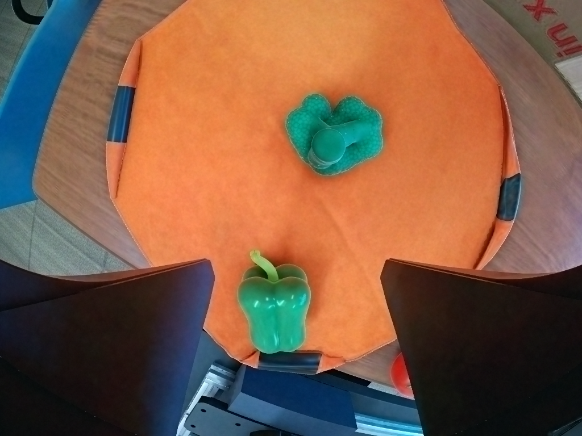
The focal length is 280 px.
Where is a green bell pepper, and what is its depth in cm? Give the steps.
Pixel: (271, 327)
Endpoints: (237, 298), (308, 307)
Apparent size = sqrt((308 - 237)**2 + (307 - 298)**2) = 72 px
Physical size ~ 4.3 cm
Depth = focal length * physical size / apparent size = 280 * 4.3 / 72 = 16.7 cm
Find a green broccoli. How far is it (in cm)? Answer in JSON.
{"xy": [323, 149], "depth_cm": 13.0}
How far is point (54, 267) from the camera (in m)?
1.039
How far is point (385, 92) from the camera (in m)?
0.170
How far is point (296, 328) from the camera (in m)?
0.167
